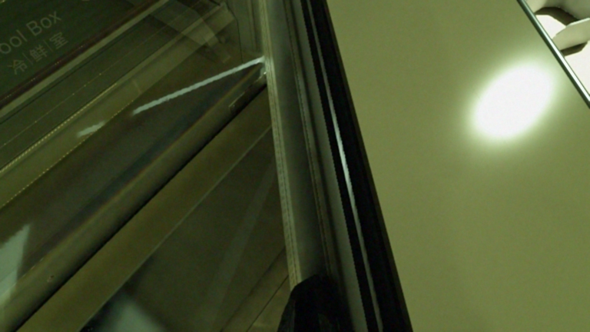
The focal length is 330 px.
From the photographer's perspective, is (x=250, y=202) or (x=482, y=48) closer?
(x=482, y=48)

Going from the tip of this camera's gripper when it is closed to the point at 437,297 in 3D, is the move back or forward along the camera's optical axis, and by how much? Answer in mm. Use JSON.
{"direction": "back", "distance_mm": 27}

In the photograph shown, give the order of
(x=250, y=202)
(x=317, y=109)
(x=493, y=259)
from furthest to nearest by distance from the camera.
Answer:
1. (x=250, y=202)
2. (x=317, y=109)
3. (x=493, y=259)

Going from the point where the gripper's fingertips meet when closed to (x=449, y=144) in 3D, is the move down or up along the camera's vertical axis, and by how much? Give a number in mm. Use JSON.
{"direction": "up", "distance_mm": 37}

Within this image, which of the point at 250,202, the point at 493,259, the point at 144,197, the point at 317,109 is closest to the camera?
the point at 493,259

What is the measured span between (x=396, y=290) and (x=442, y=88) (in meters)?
0.05

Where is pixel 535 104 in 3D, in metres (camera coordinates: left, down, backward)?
(-0.056, -0.014, -0.078)

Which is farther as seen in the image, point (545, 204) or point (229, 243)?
point (229, 243)

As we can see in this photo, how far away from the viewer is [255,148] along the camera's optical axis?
0.52 meters

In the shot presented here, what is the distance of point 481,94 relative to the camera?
0.08 metres

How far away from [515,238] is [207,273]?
0.67 meters

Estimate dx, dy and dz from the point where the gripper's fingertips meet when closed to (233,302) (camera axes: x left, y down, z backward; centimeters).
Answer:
(19.3, 37.6, -91.7)

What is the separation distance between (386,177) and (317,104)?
1.01 inches

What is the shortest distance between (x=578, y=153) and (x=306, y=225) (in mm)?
66

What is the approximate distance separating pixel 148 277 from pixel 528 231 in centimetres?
49.0

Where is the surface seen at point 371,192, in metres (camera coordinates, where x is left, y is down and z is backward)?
(-0.016, 0.006, -0.071)

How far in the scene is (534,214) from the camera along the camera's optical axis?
0.215 feet

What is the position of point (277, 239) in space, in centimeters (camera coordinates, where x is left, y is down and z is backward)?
(5.4, 22.8, -103.8)

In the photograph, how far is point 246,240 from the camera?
766 mm

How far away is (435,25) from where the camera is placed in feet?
0.30

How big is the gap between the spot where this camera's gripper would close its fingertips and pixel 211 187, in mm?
412

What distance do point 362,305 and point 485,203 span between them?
0.104 ft

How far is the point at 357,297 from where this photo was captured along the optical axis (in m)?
0.06

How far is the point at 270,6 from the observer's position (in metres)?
0.15

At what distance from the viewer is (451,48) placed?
0.09 m

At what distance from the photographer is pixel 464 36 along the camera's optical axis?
0.09 meters
